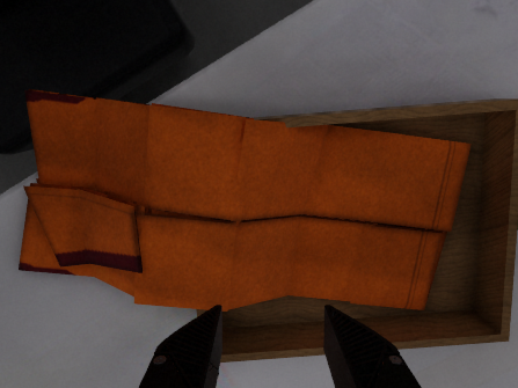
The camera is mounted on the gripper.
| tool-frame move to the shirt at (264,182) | Left 0.3 centimeters, up 6.9 centimeters, forward 8.0 centimeters. |
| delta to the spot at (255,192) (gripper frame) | Left 1.0 centimeters, up 6.1 centimeters, forward 7.8 centimeters. |
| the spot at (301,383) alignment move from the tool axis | Right 3.8 centimeters, down 15.5 centimeters. |
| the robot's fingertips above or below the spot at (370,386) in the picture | Above. |
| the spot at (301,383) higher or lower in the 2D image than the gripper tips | Lower. |
